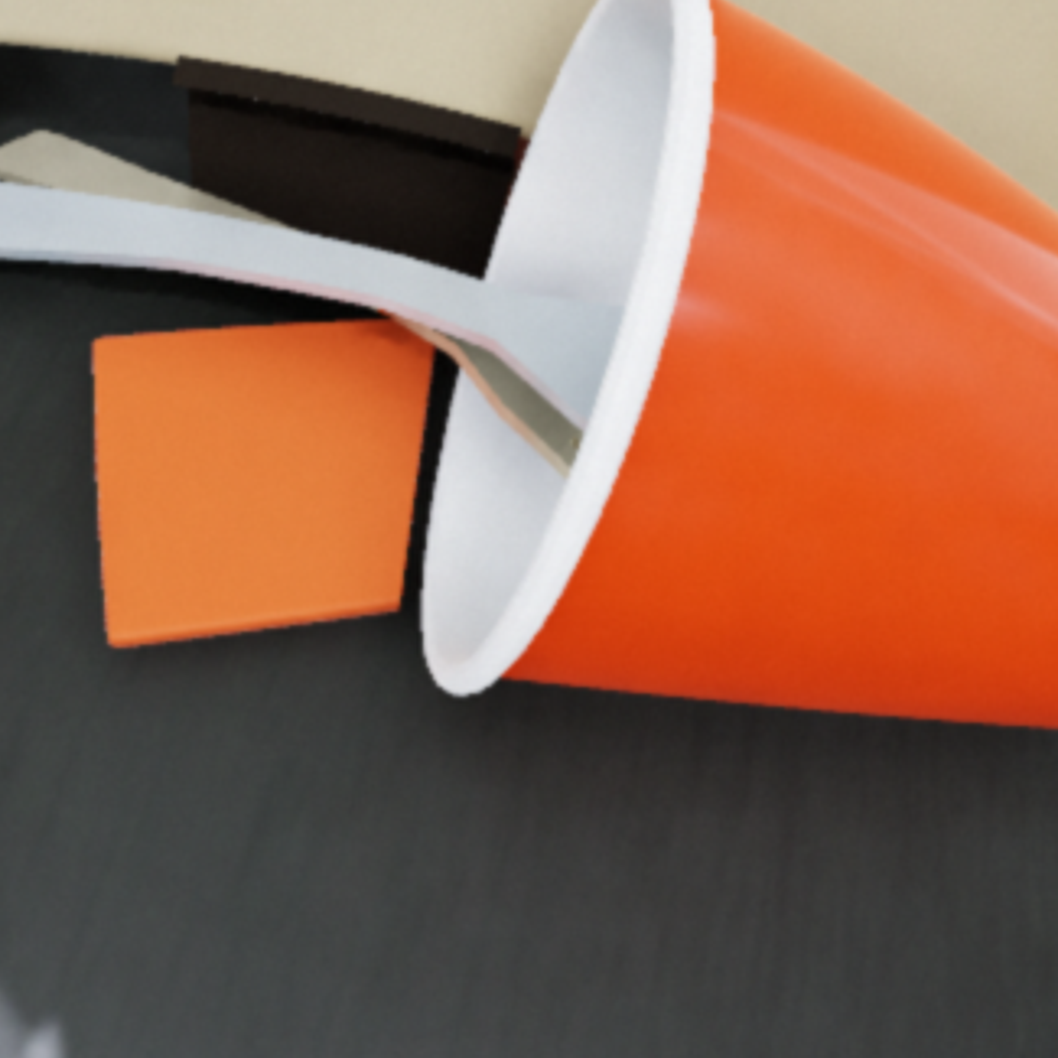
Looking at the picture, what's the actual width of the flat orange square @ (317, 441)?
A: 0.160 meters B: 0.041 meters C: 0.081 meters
B

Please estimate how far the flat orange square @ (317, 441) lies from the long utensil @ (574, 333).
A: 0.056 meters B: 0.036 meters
B

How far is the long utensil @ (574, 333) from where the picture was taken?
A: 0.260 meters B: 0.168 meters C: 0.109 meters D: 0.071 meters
C

